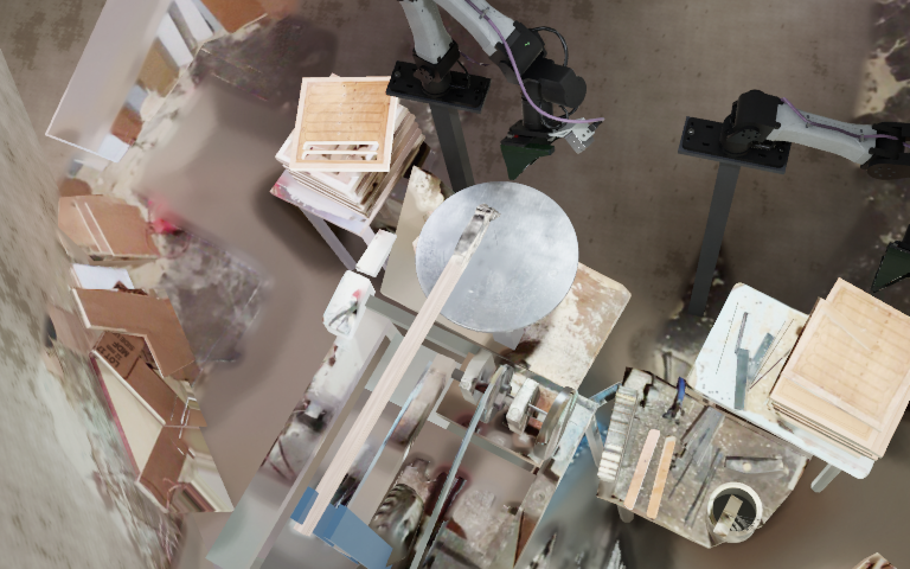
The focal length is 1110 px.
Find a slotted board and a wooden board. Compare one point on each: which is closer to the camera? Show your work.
Slotted board: at (316, 116), depth ≈ 258.9 cm
Wooden board: at (857, 349), depth ≈ 224.3 cm
Compare the depths: 224.3 < 258.9
Closer: wooden board
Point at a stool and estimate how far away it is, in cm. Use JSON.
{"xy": [773, 311], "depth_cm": 243.7}
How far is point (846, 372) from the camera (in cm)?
223.2
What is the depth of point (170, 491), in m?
2.885
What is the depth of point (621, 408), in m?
2.397
